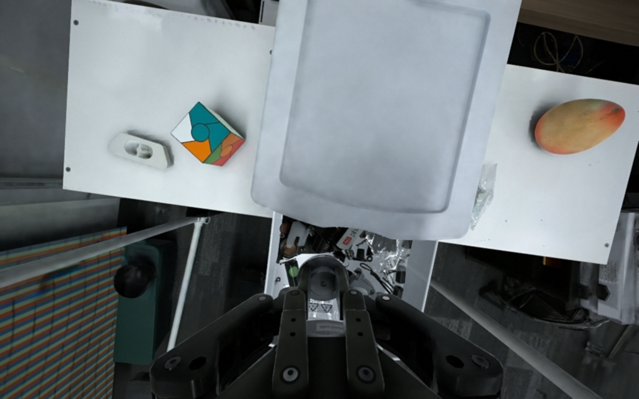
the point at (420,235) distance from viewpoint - 16.8 centimeters
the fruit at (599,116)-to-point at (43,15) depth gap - 47.4 centimeters
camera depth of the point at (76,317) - 81.7 centimeters
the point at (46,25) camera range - 74.6 centimeters
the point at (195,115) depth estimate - 27.1 centimeters
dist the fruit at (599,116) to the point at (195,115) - 51.6 centimeters
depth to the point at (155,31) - 31.7 centimeters
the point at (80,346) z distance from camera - 85.0 centimeters
